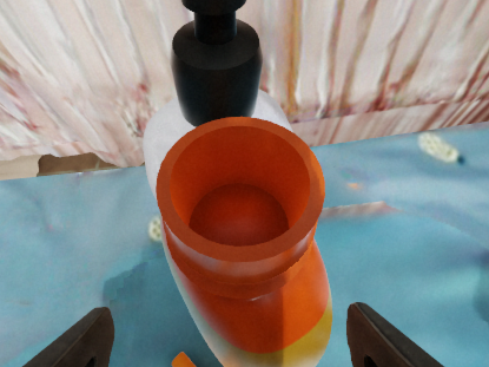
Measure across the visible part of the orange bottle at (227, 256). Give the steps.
True size ≈ 3.2 cm
Edge pixels: (167, 260), (319, 250)
Size in pixels = √((319 − 167)² + (260 − 250)²) = 152 px
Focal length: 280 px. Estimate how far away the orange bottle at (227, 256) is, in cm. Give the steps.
Distance = focal length × true size ÷ size in pixels = 280 × 3.2 ÷ 152 = 5.9 cm
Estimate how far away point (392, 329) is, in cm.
7.8
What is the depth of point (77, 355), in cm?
7.6
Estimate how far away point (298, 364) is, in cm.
5.9
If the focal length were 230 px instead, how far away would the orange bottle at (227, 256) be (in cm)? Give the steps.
Distance = focal length × true size ÷ size in pixels = 230 × 3.2 ÷ 152 = 4.8 cm
